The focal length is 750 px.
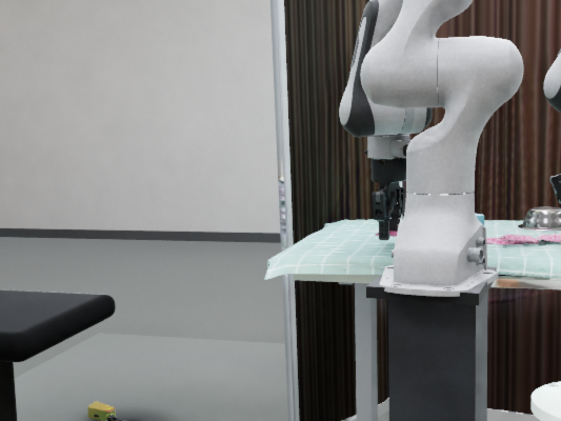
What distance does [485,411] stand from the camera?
4.275ft

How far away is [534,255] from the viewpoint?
57.17 inches

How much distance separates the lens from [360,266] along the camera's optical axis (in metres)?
1.467

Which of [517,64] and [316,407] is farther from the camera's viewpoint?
[316,407]

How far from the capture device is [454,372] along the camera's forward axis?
1.191m

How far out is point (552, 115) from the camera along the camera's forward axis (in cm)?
205.8

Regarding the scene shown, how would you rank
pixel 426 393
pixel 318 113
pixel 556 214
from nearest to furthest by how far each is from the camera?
pixel 426 393, pixel 556 214, pixel 318 113

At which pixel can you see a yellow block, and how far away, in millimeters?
(103, 413), 2536 millimeters

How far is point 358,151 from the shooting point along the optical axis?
2156mm

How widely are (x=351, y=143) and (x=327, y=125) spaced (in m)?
0.105

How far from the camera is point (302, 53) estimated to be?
1975 millimetres

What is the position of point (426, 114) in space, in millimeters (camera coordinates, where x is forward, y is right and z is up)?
(1448, 283, 186)

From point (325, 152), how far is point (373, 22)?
0.710 metres

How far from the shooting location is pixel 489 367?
2216 millimetres

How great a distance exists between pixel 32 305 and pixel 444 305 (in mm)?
1276

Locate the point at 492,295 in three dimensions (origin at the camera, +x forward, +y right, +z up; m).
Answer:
(2.189, 0.619, -0.248)

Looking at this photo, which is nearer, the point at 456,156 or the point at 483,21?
the point at 456,156

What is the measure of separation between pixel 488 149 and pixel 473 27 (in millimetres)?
348

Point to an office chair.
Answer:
[7, 332]
